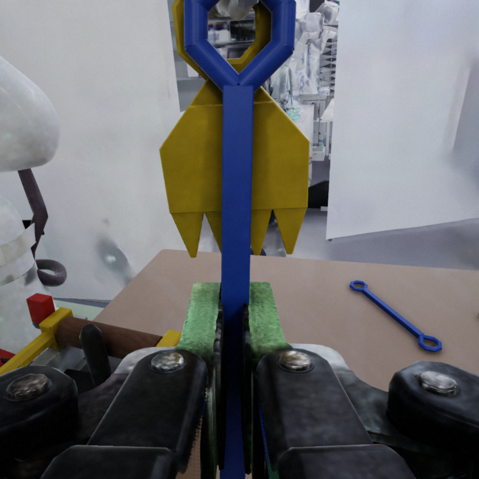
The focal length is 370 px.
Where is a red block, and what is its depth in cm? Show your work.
Position in the image: (39, 309)
Edges: (29, 310), (53, 304)
Apparent size = √((53 - 29)² + (310 - 304)²) = 25 px
Physical size ≈ 1.6 cm
Distance from the camera = focal length · physical size / apparent size = 370 · 1.6 / 25 = 23.7 cm
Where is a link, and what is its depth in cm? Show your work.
Position in the image: (406, 322)
Edges: (350, 282), (439, 350)
Apparent size = √((439 - 350)² + (350 - 282)²) = 112 px
Physical size ≈ 14.3 cm
Distance from the camera = focal length · physical size / apparent size = 370 · 14.3 / 112 = 47.2 cm
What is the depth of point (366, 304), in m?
0.476
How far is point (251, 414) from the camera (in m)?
0.062
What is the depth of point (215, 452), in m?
0.063
